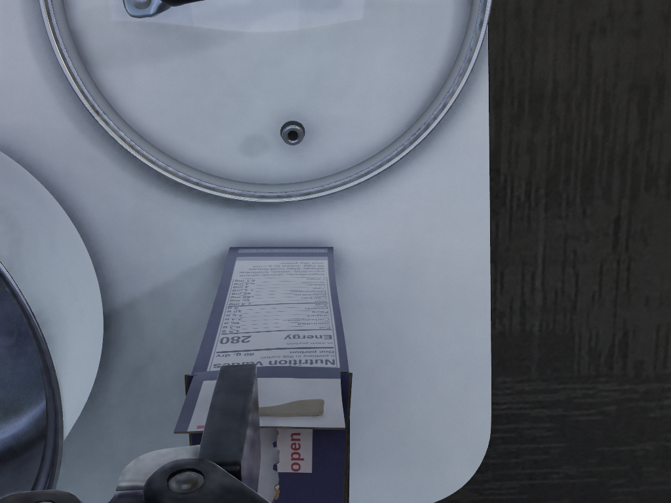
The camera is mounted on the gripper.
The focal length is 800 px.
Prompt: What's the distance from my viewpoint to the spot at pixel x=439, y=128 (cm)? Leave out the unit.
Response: 32.2

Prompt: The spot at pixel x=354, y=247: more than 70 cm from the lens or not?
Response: no

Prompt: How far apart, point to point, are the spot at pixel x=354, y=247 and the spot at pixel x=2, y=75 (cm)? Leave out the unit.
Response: 15.5

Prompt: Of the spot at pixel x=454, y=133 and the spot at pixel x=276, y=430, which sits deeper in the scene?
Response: spot at pixel x=454, y=133

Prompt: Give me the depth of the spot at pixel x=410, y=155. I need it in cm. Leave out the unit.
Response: 32.5

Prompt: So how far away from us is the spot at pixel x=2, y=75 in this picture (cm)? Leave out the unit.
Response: 31.2

